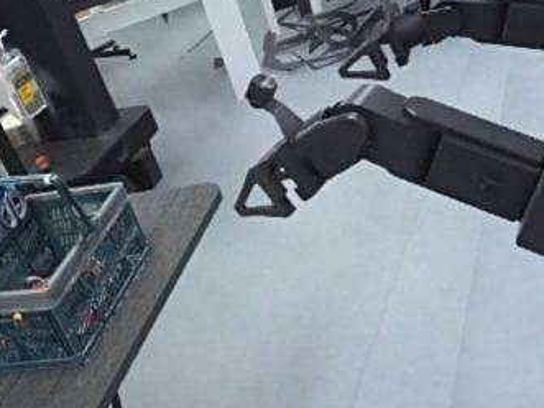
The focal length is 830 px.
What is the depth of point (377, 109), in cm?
84.1
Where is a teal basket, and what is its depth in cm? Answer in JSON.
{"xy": [12, 359], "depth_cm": 132.1}
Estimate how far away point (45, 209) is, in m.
1.473
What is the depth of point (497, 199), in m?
0.837
